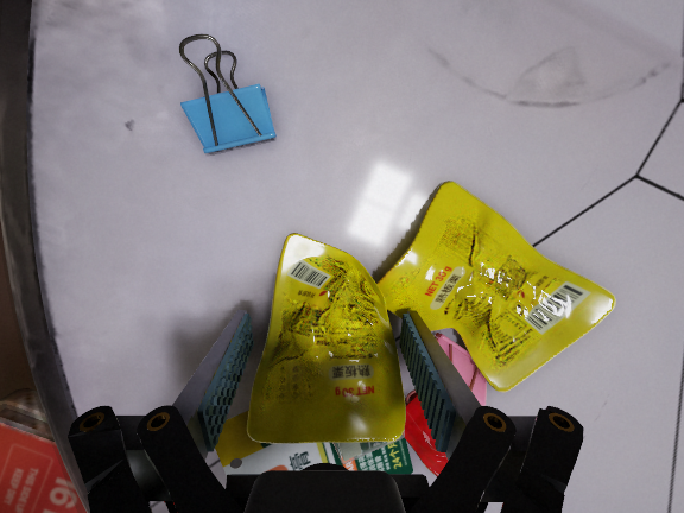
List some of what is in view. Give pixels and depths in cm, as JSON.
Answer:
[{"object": "yellow snack packet", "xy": [329, 348], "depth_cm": 14.9}, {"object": "blue binder clip", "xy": [249, 124], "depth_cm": 13.9}]

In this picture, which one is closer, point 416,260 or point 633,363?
point 416,260

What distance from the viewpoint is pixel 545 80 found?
154mm

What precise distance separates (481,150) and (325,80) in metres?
0.10

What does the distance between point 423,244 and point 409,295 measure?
0.03 metres

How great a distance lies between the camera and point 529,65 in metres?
0.15

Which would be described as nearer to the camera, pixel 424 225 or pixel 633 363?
pixel 424 225

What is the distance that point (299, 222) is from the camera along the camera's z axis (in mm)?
158

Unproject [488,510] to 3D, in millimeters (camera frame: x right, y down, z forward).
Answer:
(104, 183, 201)

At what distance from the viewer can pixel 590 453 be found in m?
0.20

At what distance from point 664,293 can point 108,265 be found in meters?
0.34

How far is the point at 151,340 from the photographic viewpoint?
0.17m

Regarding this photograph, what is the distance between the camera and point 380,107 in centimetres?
15.1

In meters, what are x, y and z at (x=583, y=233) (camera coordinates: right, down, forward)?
(0.144, -0.014, 0.170)

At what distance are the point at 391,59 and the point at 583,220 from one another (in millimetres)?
146

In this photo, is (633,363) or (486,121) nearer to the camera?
(486,121)

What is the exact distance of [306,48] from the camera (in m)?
0.14

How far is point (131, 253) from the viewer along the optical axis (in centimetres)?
15.5
